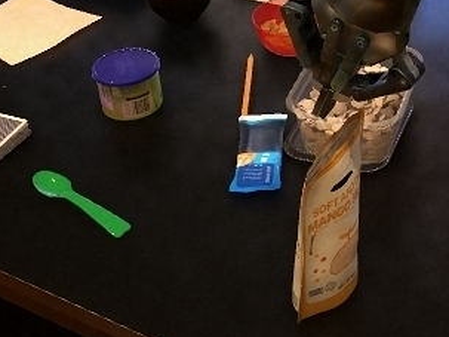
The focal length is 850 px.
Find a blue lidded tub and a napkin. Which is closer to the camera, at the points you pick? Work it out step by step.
Blue lidded tub: at (119, 98), depth ≈ 110.4 cm
Napkin: at (0, 30), depth ≈ 132.7 cm
Comparison: 110.4 < 132.7
Answer: blue lidded tub
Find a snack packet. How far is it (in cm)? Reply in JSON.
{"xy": [317, 290], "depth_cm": 82.6}
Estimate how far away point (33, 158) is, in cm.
106.7
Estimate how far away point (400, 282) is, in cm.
87.4
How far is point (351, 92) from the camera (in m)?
0.696
